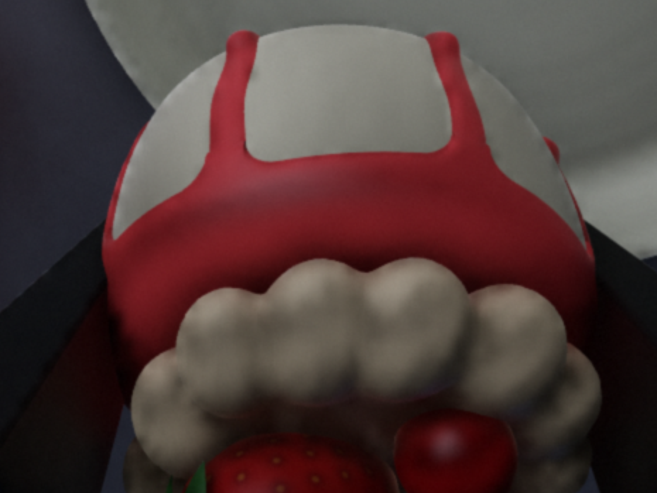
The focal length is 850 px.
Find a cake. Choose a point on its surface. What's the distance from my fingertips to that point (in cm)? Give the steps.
Where the fingertips would meet: pixel (334, 241), depth ≈ 12.6 cm
Cake: pixel (385, 380), depth ≈ 8.3 cm
Forward = object depth − fingertip depth = 8.3 − 12.6 = -4.3 cm
Right of the fingertips ≈ 0.3 cm
Down from the fingertips ≈ 0.8 cm
Total distance = √(forward² + right² + down²) = √((-4.3)² + 0.3² + 0.8²) = 4.4 cm
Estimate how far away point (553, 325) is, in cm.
8.9
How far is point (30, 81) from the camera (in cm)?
21.1
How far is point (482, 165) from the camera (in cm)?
9.6
